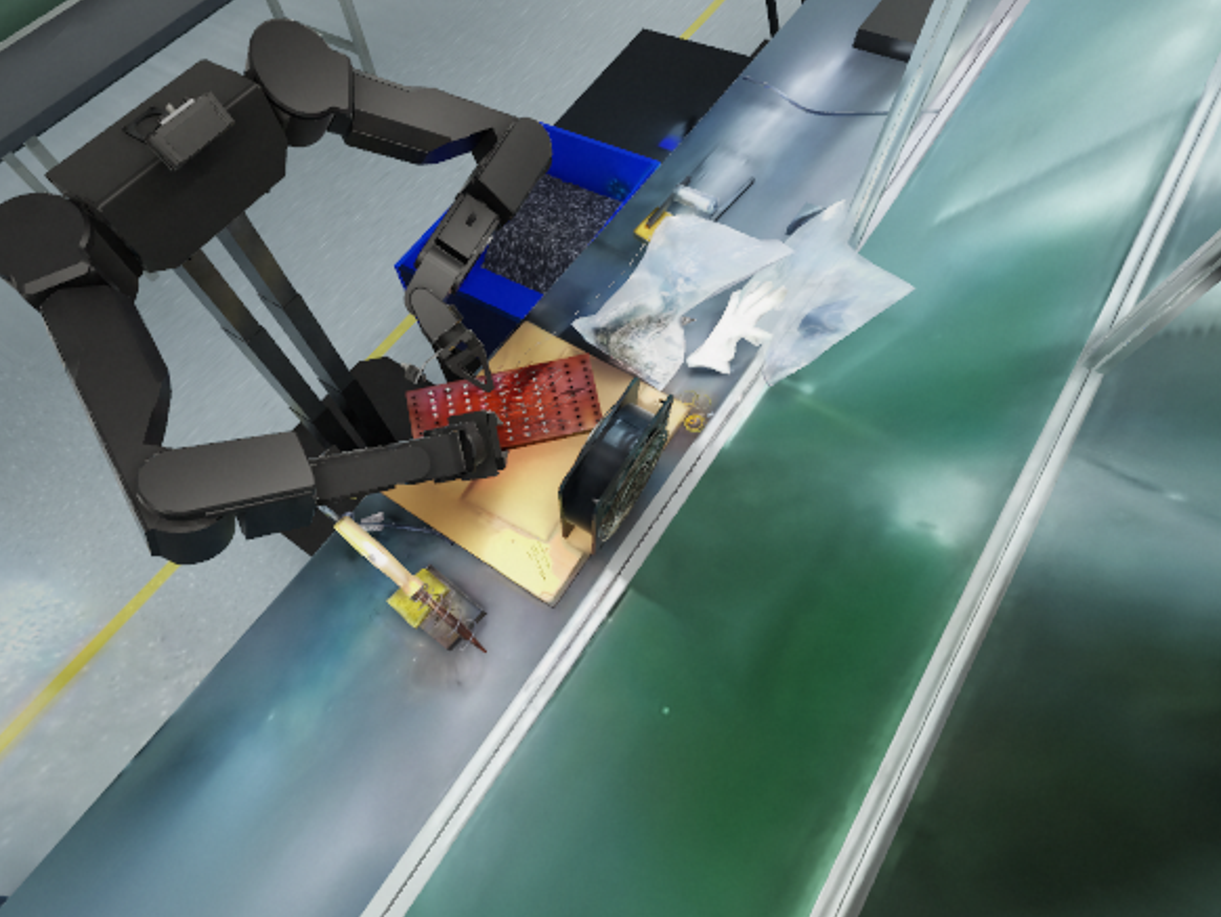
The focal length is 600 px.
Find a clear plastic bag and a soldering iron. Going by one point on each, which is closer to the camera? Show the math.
Clear plastic bag: at (693, 250), depth ≈ 107.1 cm
Soldering iron: at (347, 523), depth ≈ 80.6 cm
Compare the depths: 80.6 < 107.1
Answer: soldering iron
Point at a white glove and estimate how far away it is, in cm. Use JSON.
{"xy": [752, 313], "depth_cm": 102.9}
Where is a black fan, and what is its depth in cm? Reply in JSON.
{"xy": [632, 450], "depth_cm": 79.1}
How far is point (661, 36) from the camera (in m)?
1.862
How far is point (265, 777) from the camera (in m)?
0.863
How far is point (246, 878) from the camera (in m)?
0.811
